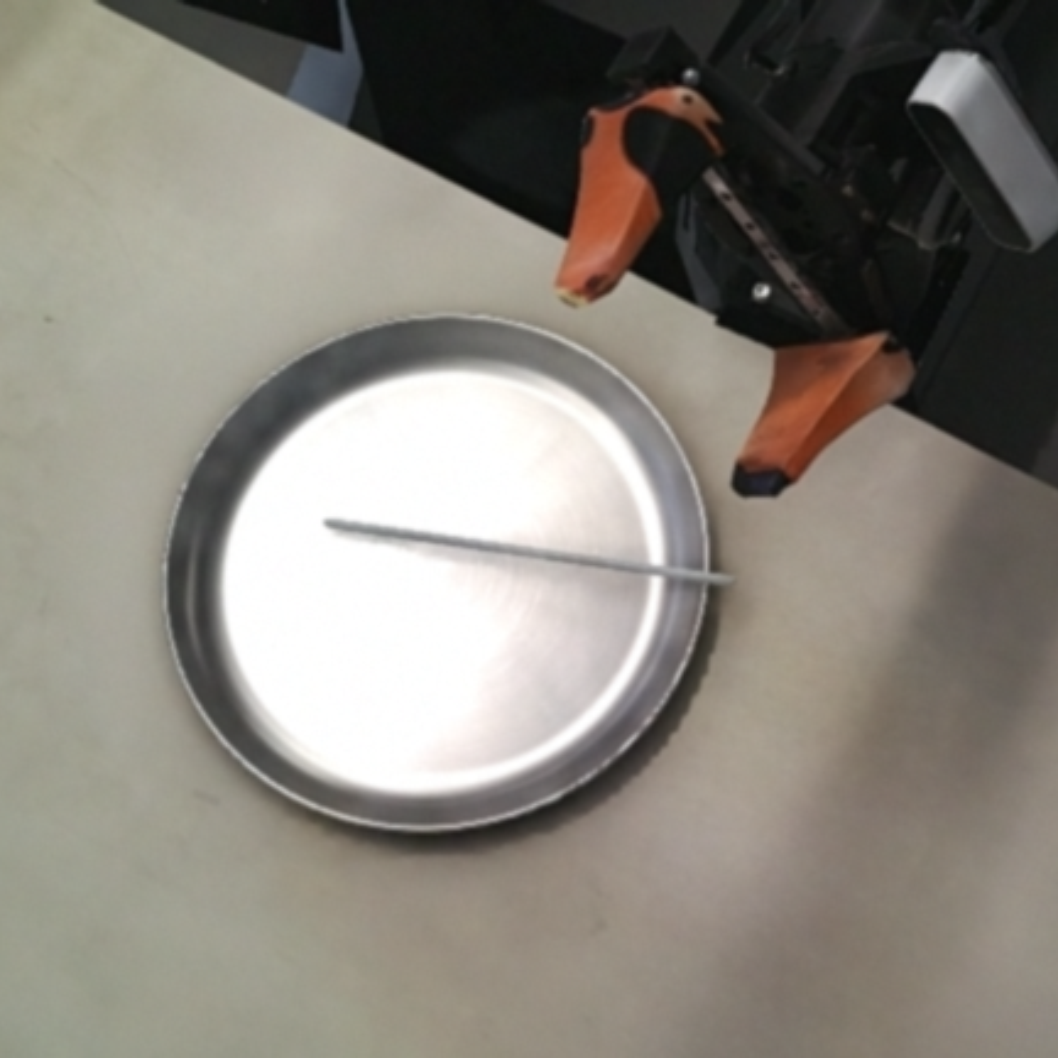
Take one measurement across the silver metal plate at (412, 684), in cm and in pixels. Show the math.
Actual size ≈ 25.9 cm
Edges: (435, 313), (435, 832)
Size in the image = 832 - 313 = 519 px
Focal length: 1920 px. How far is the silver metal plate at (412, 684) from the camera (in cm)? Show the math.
Distance = focal length · actual size / size in the image = 1920 · 25.9 / 519 = 95.8 cm
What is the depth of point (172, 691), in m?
0.910
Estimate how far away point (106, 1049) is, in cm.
85.3
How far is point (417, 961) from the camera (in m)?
0.864
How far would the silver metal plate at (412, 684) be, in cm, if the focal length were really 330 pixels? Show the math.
Distance = focal length · actual size / size in the image = 330 · 25.9 / 519 = 16.5 cm
